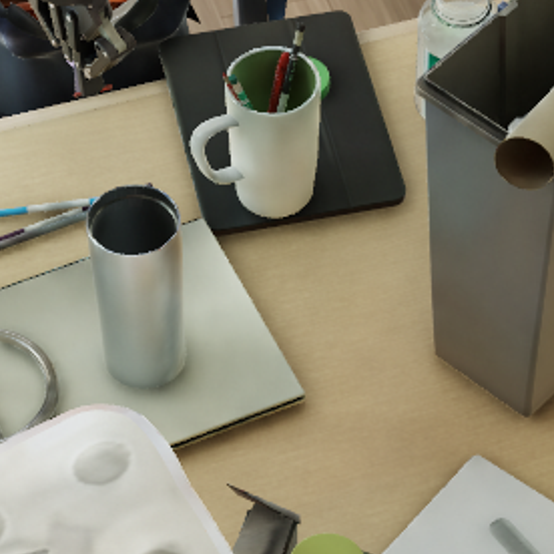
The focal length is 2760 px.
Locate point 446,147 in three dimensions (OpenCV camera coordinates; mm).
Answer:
(138, -105, 2248)

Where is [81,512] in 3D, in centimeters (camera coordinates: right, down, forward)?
(-14.4, 17.4, 203.5)

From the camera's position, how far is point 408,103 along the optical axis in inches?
105.52

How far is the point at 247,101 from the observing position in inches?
96.76

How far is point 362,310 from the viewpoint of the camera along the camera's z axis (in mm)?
2521

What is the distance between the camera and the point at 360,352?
249.1cm

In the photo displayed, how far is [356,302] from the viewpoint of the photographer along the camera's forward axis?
252.7 centimetres

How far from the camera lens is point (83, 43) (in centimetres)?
236.5

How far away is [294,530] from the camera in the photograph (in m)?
2.257

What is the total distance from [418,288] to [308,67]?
0.746ft

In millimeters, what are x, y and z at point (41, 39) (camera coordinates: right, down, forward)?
(-225, -227, 2652)

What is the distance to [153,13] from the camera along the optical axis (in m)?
2.688

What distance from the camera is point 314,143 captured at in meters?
2.516
